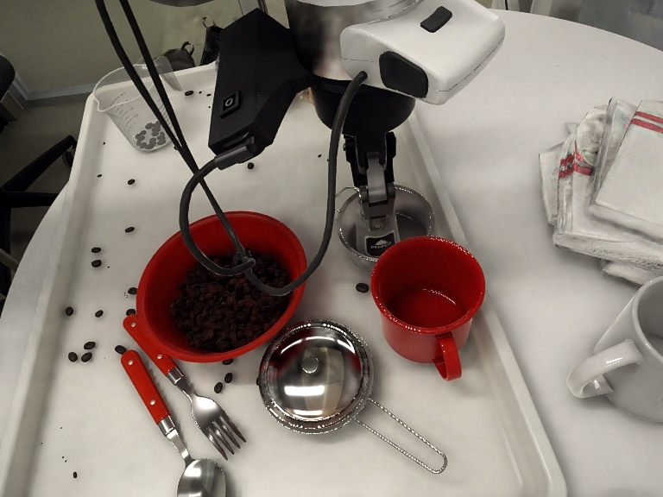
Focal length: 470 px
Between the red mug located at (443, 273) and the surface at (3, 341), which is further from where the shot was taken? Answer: surface at (3, 341)
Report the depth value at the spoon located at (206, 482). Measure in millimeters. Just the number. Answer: 384
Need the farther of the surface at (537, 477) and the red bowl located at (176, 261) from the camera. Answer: red bowl located at (176, 261)
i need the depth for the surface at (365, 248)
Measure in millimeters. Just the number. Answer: 474
